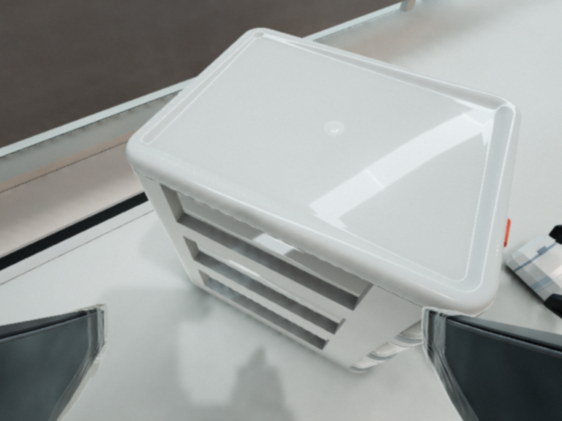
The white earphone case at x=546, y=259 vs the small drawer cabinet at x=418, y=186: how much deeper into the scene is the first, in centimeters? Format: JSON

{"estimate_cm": 13.1}

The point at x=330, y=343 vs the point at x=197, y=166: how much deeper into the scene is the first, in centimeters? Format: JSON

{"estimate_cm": 6.6}

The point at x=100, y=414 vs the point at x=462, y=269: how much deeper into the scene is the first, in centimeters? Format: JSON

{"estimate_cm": 9.5}

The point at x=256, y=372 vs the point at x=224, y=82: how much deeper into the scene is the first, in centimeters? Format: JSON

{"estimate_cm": 5.8}

